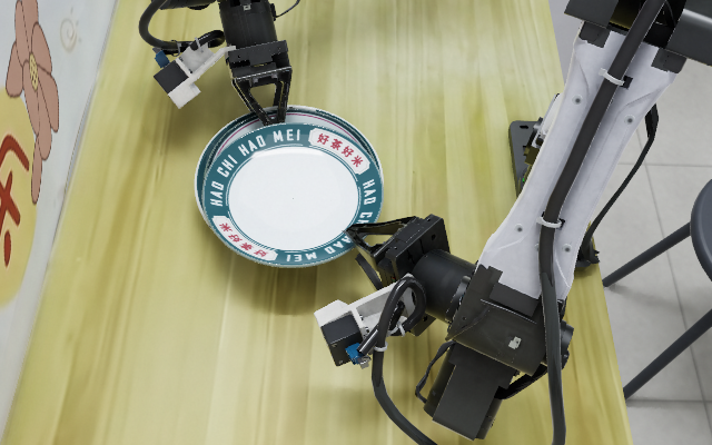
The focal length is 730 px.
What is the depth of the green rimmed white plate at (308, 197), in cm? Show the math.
Physical span: about 18.8 cm
Edges: (202, 195), (383, 195)
Span in the image = 383 - 202 = 181 px
Depth = focal length * physical span / span in the image = 730 * 18.8 / 181 = 75.8 cm
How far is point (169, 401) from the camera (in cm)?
71.4
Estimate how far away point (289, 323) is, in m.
0.76
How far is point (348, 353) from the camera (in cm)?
60.8
